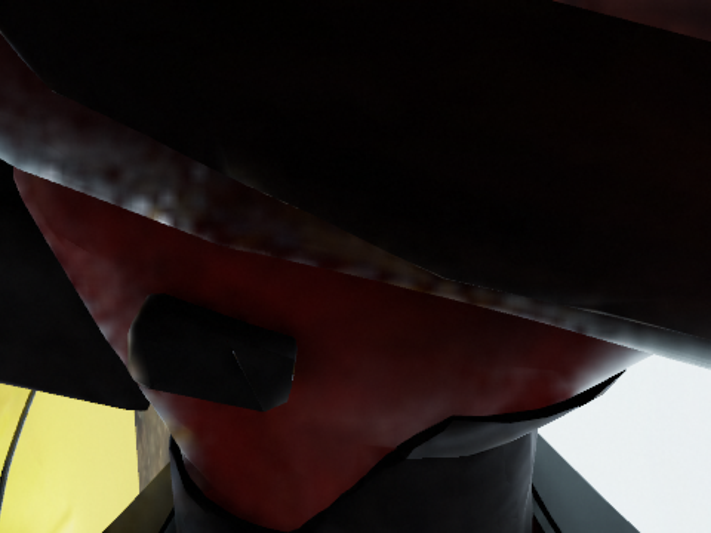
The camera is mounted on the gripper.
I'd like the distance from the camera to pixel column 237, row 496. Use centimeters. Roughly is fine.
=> It's roughly 6 cm from the lens.
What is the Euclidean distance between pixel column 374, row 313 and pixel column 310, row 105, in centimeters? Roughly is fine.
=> I get 2 cm.
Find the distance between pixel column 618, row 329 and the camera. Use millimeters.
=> I'd say 36 mm.
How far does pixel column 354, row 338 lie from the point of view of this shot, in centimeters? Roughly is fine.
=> Estimated at 4 cm.
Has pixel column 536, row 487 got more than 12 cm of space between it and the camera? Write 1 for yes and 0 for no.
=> 0
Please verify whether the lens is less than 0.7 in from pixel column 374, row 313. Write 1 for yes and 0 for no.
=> 0
